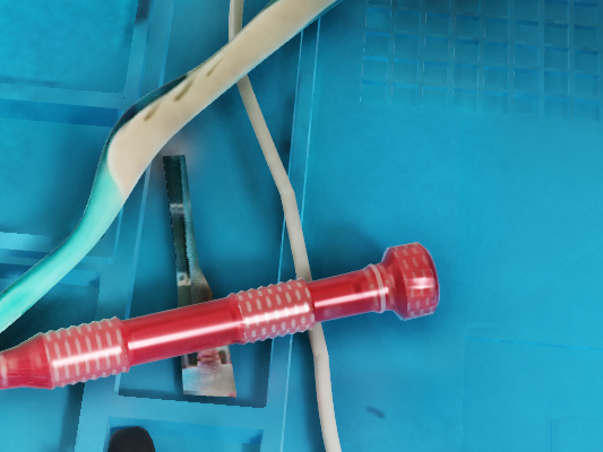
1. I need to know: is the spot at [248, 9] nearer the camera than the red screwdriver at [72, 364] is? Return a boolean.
false
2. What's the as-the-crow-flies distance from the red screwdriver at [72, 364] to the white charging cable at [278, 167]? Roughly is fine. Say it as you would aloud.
seven centimetres
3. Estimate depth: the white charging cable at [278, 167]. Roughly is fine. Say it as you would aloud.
forty-three centimetres
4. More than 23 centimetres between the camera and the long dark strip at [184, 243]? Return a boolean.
true
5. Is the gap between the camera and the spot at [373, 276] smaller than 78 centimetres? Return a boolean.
true
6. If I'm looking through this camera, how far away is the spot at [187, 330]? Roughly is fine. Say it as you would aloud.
forty centimetres
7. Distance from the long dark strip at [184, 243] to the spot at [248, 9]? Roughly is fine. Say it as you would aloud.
seven centimetres
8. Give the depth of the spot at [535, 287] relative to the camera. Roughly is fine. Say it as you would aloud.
forty-three centimetres
